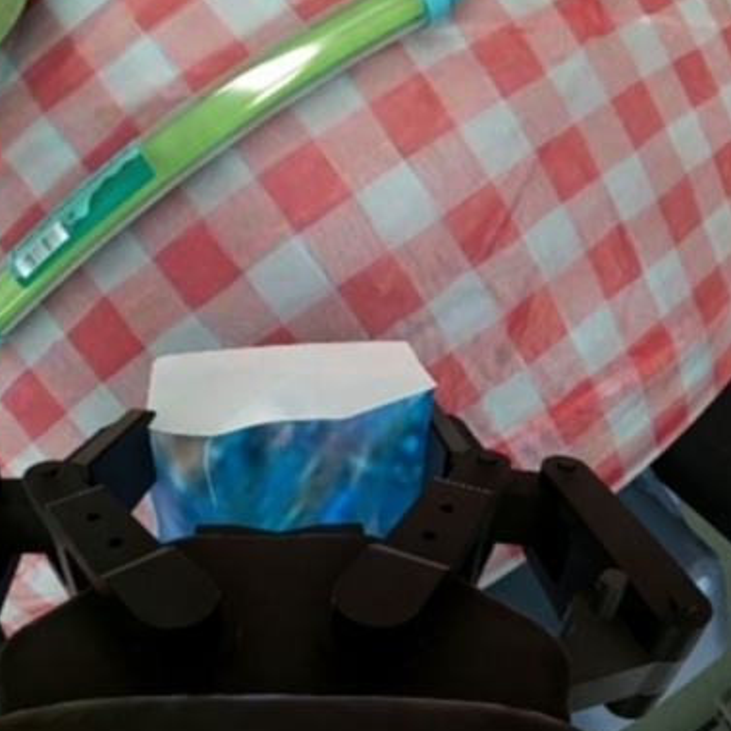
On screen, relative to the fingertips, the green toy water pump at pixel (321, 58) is higher.
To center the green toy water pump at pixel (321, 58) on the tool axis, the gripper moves 1.6 centimetres right and 12.9 centimetres up.
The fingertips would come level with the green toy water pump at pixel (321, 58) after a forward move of 6.1 centimetres.
